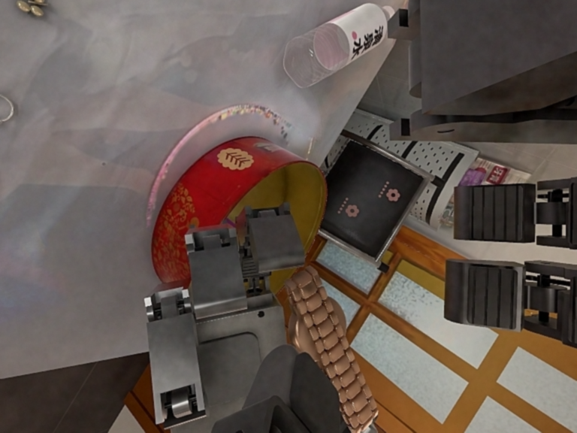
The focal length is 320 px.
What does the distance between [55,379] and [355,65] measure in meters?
1.684

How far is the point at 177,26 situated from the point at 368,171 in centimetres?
92.4

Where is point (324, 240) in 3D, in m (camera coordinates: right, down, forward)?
(0.182, 0.121, 1.624)

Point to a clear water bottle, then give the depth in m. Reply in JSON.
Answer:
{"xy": [348, 37], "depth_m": 0.417}

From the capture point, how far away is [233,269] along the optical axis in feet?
0.484

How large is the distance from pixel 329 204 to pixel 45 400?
4.871 feet

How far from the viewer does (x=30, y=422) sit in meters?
1.375

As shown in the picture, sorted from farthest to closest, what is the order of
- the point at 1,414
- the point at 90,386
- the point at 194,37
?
1. the point at 90,386
2. the point at 1,414
3. the point at 194,37

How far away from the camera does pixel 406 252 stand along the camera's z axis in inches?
57.44

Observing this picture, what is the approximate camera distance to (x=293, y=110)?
495 mm

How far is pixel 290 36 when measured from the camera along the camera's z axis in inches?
16.31

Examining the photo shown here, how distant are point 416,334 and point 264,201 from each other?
1.138m

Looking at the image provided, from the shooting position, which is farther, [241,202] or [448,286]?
[241,202]

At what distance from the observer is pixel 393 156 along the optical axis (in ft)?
3.695

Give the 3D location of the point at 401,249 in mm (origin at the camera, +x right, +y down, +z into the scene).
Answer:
(522, 151, 1470)

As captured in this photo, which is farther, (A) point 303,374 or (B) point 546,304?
(B) point 546,304

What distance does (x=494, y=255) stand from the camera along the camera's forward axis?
4.382 feet

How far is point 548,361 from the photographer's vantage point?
1178 mm
